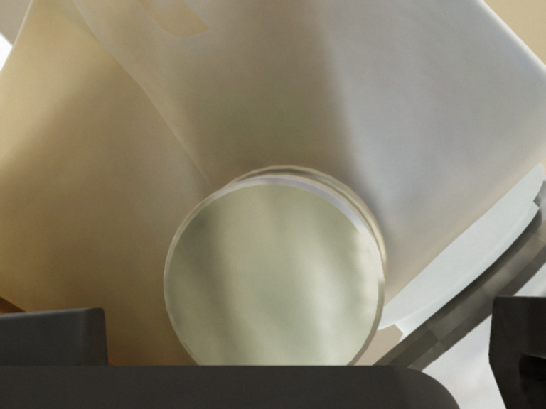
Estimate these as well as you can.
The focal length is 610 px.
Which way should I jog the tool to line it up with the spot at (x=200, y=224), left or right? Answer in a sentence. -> With the gripper as reference, the spot at (x=200, y=224) sits to the left.
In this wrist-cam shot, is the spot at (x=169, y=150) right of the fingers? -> nope
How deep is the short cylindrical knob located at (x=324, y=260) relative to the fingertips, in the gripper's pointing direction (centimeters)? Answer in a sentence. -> Projected onto the approach axis, the distance from the fingertips to the short cylindrical knob located at (x=324, y=260) comes to 1.1 cm.
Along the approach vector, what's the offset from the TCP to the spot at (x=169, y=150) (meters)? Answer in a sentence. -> Along the gripper's pointing direction, the spot at (x=169, y=150) lies ahead of the fingertips by 0.049 m.
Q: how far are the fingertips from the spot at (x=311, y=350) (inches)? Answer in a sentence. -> The distance separating the spot at (x=311, y=350) from the fingertips is 0.5 in.
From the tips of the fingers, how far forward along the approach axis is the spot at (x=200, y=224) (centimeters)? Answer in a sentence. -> Only counting the approach direction, the spot at (x=200, y=224) is forward of the fingertip plane by 1.6 cm.
